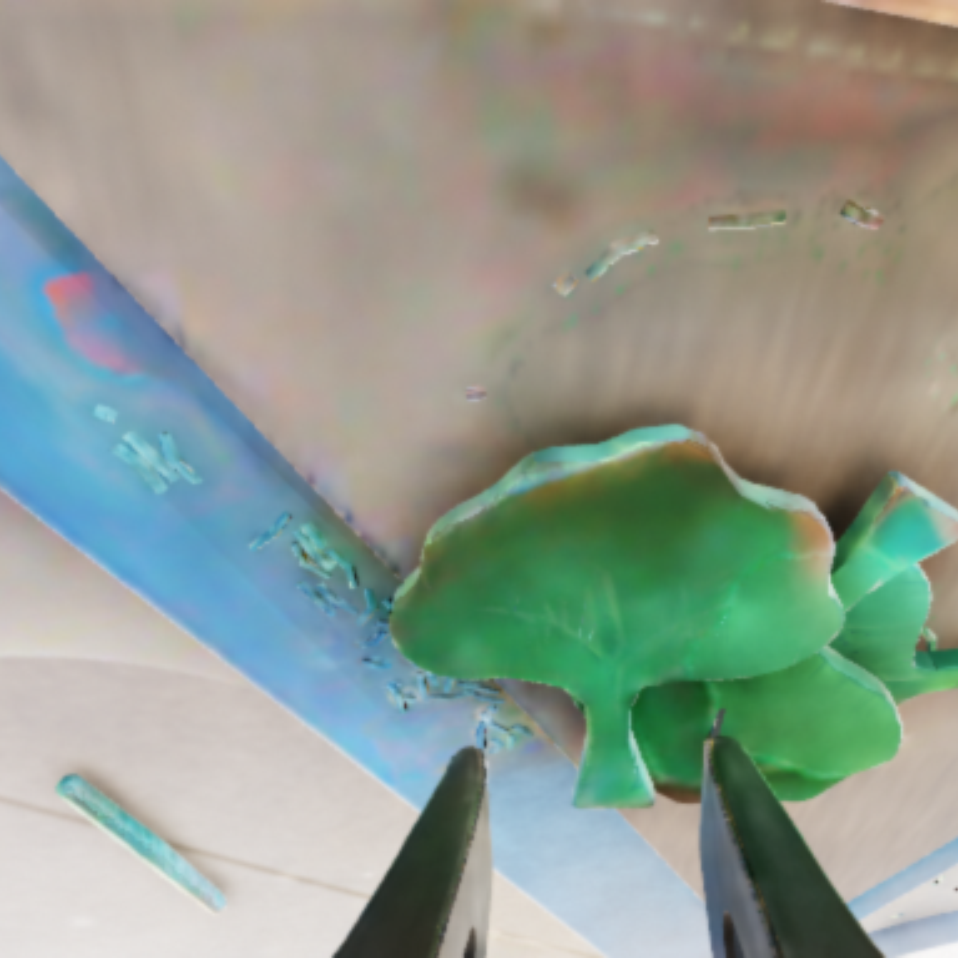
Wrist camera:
the green stick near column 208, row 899 left-right relation to gripper: Left
required lateral move for pixel column 856, row 717: Right
fingertips to pixel column 614, row 876: 86 mm
forward distance from the fingertips along the approach axis to the green stick: 57 mm
